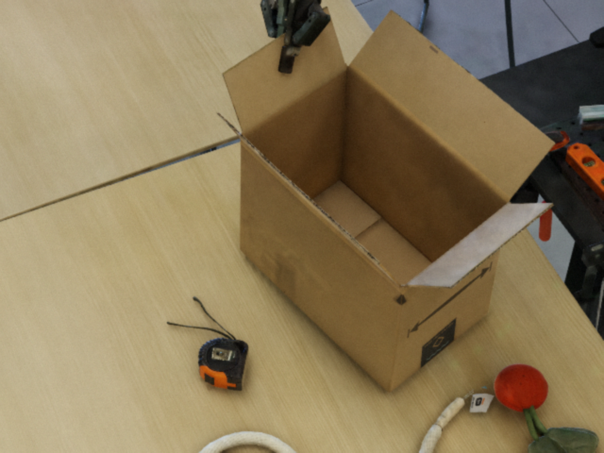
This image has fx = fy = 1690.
- How far apart, point to point, are the plush radish located at (531, 384) and the brown cardboard box located at (359, 179), in m?
- 0.44 m
- How far apart, point to point, are the spirit level located at (595, 166) and the surface at (378, 296), in m?
- 0.52 m
- How far apart, point to point, are the surface at (285, 432) and the surface at (262, 129), in m?
- 0.43 m
- How far apart, point to point, are the surface at (262, 324) and the white rope toy located at (244, 438), in m?
- 0.21 m
- How far apart, point to point, are the surface at (58, 103) and the surface at (109, 290), in m?
- 0.39 m
- If I'm looking through this camera, how far away is the brown cardboard box located at (359, 179), in m?
- 2.58 m
- How far does the white rope toy located at (244, 438) lie from the point of view of this shot, in m?
- 2.34 m
